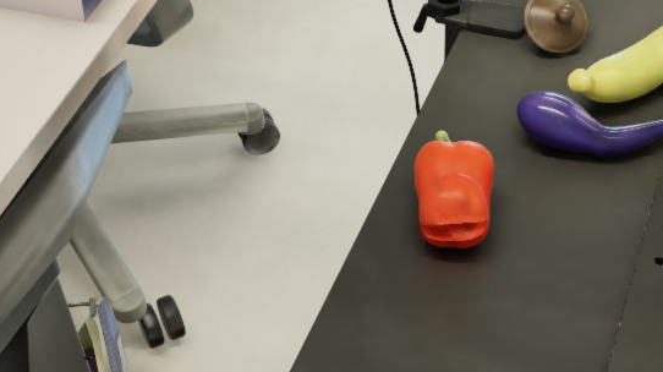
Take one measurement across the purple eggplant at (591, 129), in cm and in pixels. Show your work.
Real size ≈ 8.3 cm
Endpoints: (516, 110), (647, 144)
Size in the image = √((647 - 516)² + (144 - 110)²) = 135 px
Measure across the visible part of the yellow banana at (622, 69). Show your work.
Real size ≈ 3.2 cm
Endpoints: (614, 53), (636, 97)
Size in the image = √((636 - 614)² + (97 - 53)²) = 49 px
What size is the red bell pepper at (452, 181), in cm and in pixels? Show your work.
Real size ≈ 6.2 cm
Endpoints: (448, 247), (456, 142)
Size in the image = √((456 - 448)² + (247 - 142)²) = 105 px
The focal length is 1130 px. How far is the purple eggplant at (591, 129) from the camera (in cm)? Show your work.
Distance from the camera = focal length · real size / size in the image = 1130 · 8.3 / 135 = 69.5 cm
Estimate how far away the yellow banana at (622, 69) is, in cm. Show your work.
Distance from the camera = focal length · real size / size in the image = 1130 · 3.2 / 49 = 73.8 cm
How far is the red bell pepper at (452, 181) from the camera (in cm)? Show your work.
Distance from the camera = focal length · real size / size in the image = 1130 · 6.2 / 105 = 66.7 cm
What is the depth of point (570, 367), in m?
0.608
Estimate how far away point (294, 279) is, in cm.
158.2
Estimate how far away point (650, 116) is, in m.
0.738
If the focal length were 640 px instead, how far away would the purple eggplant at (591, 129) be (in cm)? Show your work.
Distance from the camera = focal length · real size / size in the image = 640 · 8.3 / 135 = 39.3 cm
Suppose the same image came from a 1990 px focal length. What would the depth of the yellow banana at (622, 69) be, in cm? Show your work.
Distance from the camera = focal length · real size / size in the image = 1990 · 3.2 / 49 = 130.0 cm
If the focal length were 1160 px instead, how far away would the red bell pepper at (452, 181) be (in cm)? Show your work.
Distance from the camera = focal length · real size / size in the image = 1160 · 6.2 / 105 = 68.5 cm
